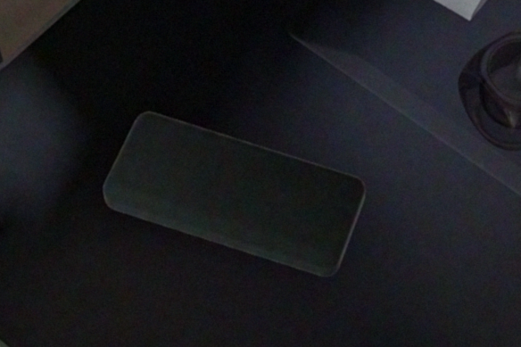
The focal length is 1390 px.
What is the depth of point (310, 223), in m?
0.869
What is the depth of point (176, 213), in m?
0.865
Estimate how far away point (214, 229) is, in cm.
86.5
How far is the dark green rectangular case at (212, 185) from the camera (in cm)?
87.2
